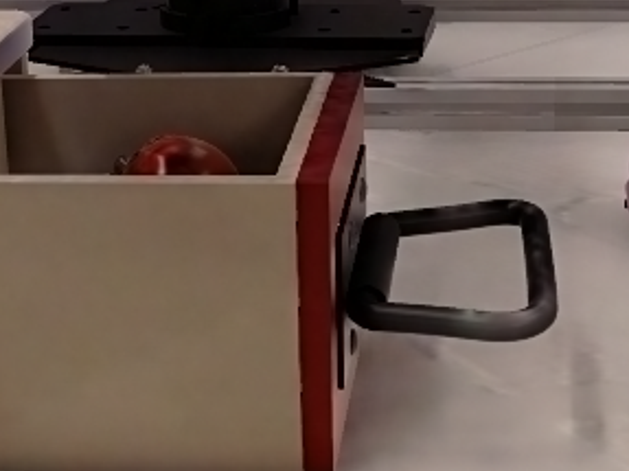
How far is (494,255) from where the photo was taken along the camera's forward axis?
2.210ft

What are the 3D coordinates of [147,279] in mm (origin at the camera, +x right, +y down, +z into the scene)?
(-45, 12, 490)

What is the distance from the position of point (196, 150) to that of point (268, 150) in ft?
0.161

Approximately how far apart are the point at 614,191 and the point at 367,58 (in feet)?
0.531

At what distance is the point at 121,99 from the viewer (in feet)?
1.925

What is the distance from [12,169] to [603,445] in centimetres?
21.5

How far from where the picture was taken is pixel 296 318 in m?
0.490

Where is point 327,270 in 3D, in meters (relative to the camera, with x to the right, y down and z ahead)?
(0.004, 0.009, 0.485)

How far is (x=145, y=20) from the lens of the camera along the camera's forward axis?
0.908m

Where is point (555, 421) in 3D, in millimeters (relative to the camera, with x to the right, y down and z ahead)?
(72, 56, 541)

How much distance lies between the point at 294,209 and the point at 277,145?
111mm

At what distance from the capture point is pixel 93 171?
597 mm

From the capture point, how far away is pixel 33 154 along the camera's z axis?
0.596 meters

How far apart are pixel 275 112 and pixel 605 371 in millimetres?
134

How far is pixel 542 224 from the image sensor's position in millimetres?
562

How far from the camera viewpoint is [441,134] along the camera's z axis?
32.24 inches

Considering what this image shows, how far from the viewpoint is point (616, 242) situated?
0.684 m
